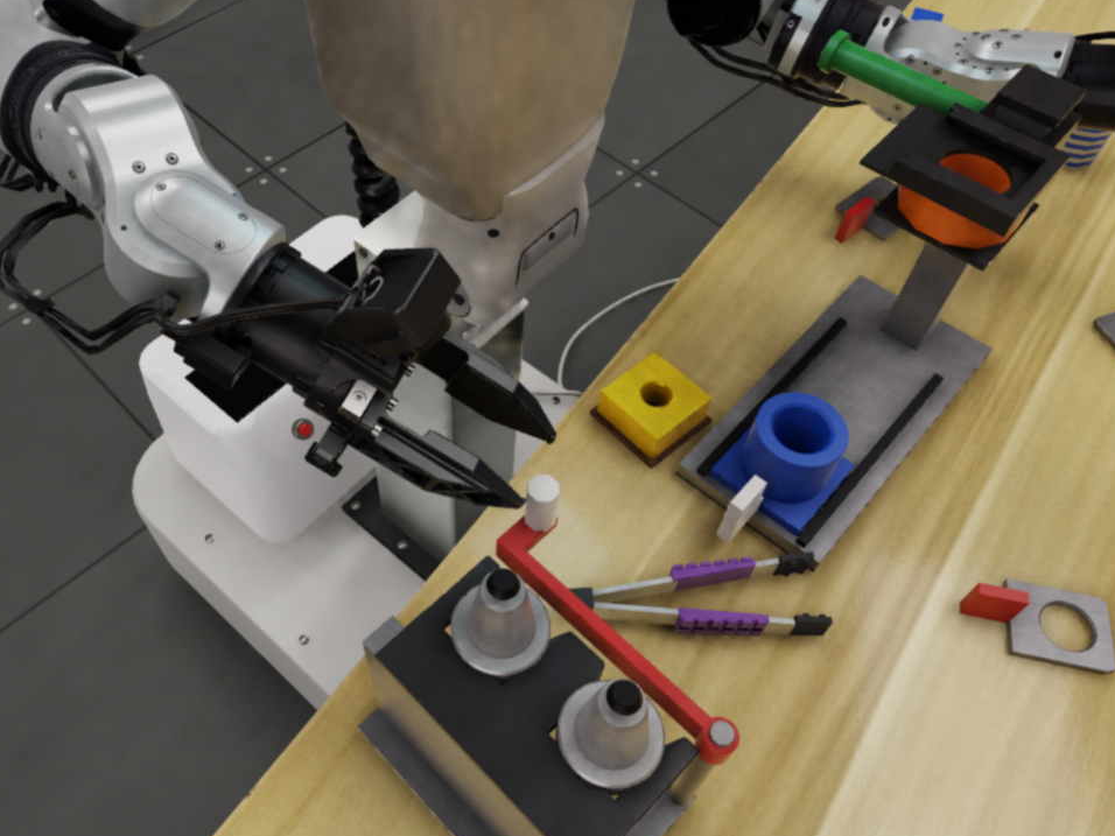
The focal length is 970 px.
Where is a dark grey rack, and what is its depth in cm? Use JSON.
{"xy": [520, 826], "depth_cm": 40.3}
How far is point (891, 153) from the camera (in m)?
0.485
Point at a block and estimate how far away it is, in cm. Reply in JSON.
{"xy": [649, 422], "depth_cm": 58.1}
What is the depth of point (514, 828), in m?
0.415
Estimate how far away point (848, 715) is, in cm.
50.5
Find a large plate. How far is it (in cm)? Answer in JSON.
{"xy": [1022, 629], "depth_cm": 52.5}
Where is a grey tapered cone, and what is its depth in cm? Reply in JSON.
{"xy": [621, 732], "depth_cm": 36.6}
